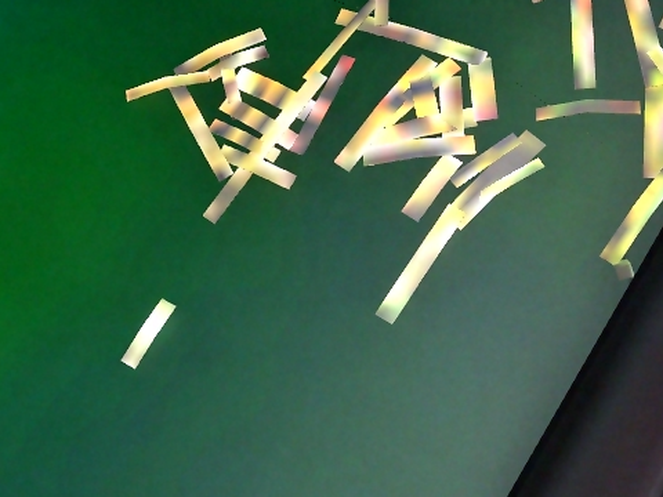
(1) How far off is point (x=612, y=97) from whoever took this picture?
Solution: 16.2 centimeters
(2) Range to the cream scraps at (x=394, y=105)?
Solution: 16.5 centimeters
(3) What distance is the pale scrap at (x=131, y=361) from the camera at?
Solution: 15.7 centimeters
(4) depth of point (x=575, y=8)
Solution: 16.7 centimeters
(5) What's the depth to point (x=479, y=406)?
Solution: 14.7 centimeters
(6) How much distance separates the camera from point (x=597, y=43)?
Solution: 16.6 centimeters
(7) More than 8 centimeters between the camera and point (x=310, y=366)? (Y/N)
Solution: Y
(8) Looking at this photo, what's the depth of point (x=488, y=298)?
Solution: 15.3 centimeters
